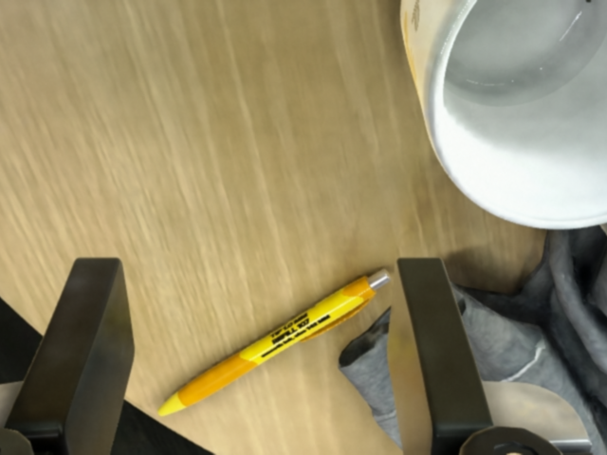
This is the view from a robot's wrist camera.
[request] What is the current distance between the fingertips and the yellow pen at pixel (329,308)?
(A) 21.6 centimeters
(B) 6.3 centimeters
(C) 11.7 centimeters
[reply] A
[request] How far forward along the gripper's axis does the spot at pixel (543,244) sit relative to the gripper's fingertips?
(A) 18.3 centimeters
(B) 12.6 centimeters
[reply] A
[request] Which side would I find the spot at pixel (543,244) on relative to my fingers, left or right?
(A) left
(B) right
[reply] B
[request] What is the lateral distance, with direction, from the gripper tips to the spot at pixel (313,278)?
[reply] Right: 1.7 centimeters.
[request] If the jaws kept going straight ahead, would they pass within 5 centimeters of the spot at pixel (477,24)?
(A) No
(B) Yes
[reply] A
